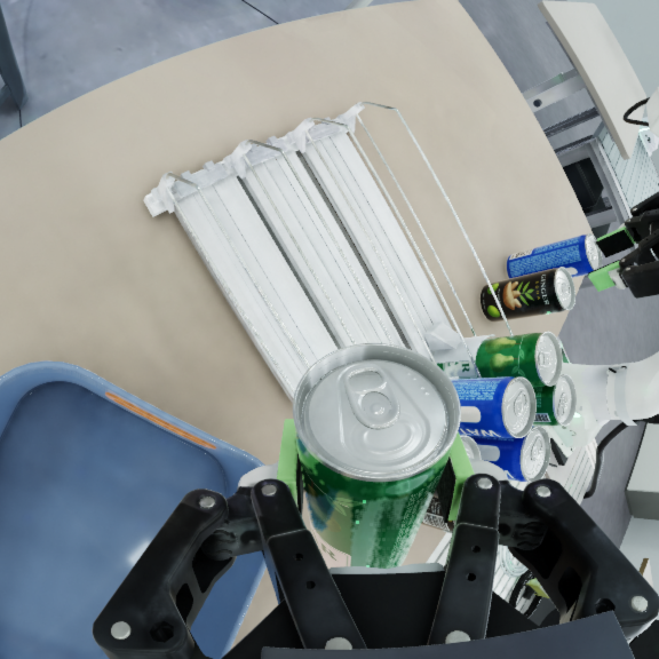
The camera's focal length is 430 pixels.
In the gripper's forward direction, the gap from the tips to the black beverage can at pixel (528, 288) measures 0.312 m.
Measured left/right from the fingertips, the black beverage can at pixel (528, 288) sits 0.214 m right.
